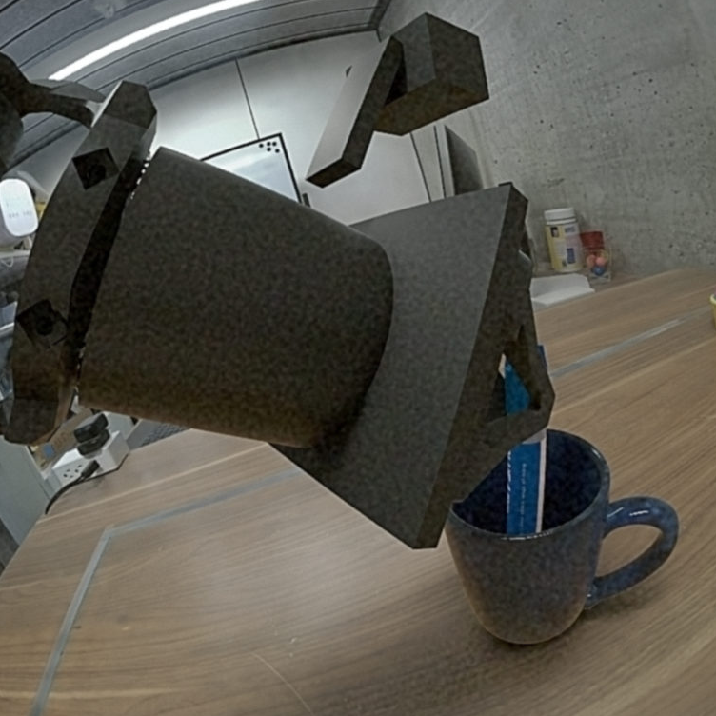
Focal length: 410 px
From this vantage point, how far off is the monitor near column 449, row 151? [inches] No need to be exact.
36

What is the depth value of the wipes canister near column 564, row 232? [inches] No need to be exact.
46

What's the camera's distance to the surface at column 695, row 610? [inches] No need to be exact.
6

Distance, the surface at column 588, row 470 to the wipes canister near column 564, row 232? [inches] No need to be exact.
48

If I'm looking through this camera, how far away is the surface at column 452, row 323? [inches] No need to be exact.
3

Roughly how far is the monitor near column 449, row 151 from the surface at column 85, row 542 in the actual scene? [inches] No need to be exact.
41

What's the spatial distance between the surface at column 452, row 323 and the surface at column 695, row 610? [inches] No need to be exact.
10

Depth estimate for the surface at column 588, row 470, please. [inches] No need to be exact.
7

